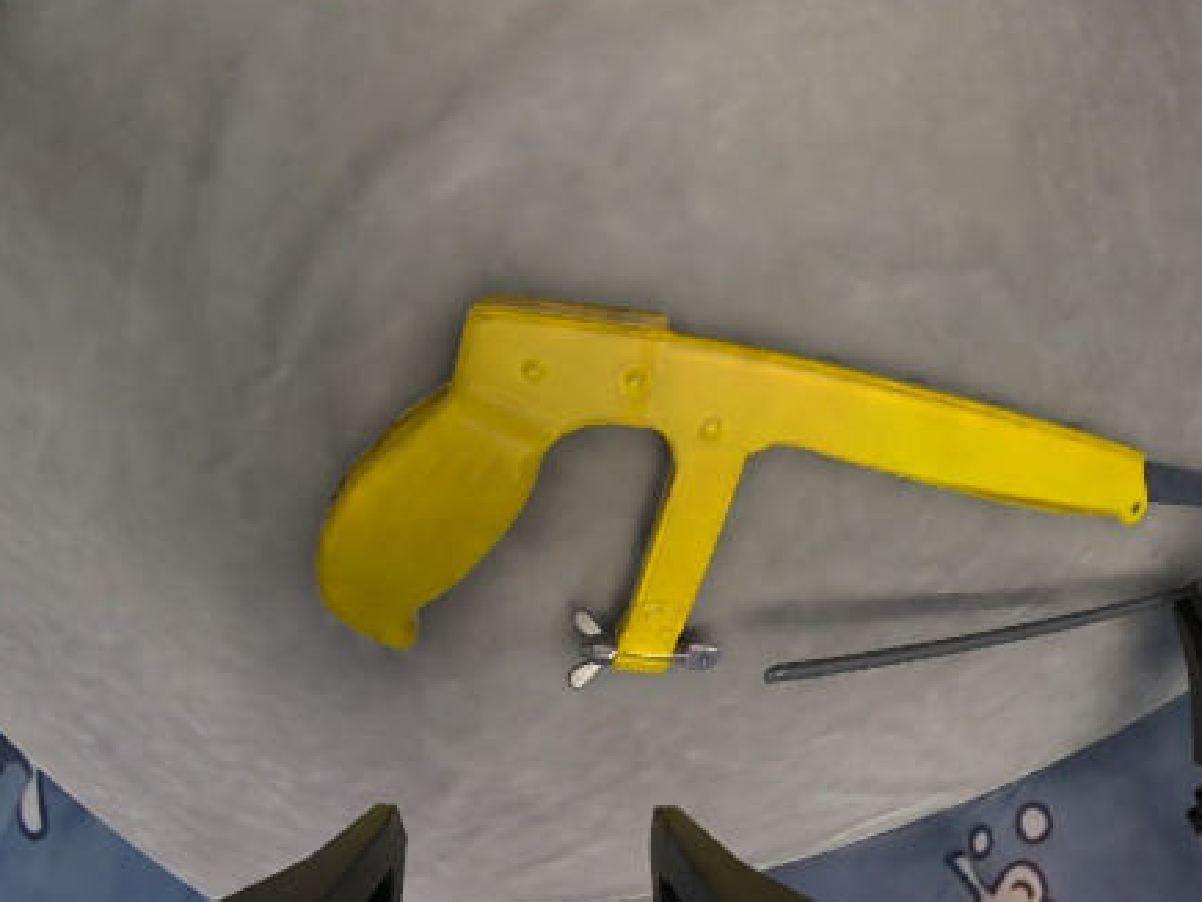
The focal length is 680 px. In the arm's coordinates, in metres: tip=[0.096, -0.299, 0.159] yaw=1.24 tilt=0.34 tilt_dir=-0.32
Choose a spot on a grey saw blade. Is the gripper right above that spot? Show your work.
Grey saw blade: at (806, 671)
Spot straight below the gripper: (530, 558)
Error right in the picture ≈ 0.090 m
Error up in the picture ≈ -0.027 m
Picture right, in the arm's axes = (cos(yaw), sin(yaw)) = (cos(1.24), sin(1.24)) = (0.325, 0.946)
Picture up, in the arm's axes = (-sin(yaw), cos(yaw)) = (-0.946, 0.325)
Move = error right × picture right + error up × picture up = 0.090 × (0.325, 0.946) + (-0.027) × (-0.946, 0.325) = (0.055, 0.076) m
Target = tip + move = (0.096, -0.299) + (0.055, 0.076) = (0.151, -0.223) m
Distance to move = √(0.055² + 0.076²) = 0.094 m
Lined up (within 0.02 m)? 0.094 ≥ 0.02, so no
